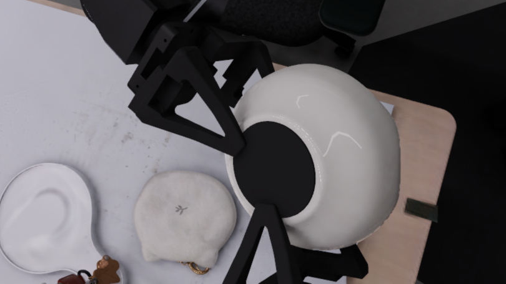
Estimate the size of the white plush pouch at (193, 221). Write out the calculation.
Real size ≈ 15.1 cm
Edges: (133, 207), (232, 231)
Size in pixels = √((232 - 133)² + (231 - 207)²) = 102 px
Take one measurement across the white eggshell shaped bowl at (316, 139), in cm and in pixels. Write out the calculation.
Real size ≈ 12.9 cm
Edges: (312, 63), (312, 249)
Size in pixels = 249 - 63 = 186 px
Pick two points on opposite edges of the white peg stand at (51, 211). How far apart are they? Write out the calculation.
Real size ≈ 16.7 cm
Edges: (49, 272), (53, 162)
Size in pixels = √((53 - 49)² + (272 - 162)²) = 110 px
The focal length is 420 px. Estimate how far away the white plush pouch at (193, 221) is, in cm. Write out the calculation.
Distance = focal length · real size / size in pixels = 420 · 15.1 / 102 = 62.2 cm
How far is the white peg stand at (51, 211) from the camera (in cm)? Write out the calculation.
Distance = focal length · real size / size in pixels = 420 · 16.7 / 110 = 63.8 cm
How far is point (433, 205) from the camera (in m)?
0.59
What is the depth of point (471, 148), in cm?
94.0
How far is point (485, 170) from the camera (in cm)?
92.6
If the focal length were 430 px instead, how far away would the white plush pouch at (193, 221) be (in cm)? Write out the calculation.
Distance = focal length · real size / size in pixels = 430 · 15.1 / 102 = 63.7 cm
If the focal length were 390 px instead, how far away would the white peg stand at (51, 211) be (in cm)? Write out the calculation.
Distance = focal length · real size / size in pixels = 390 · 16.7 / 110 = 59.2 cm
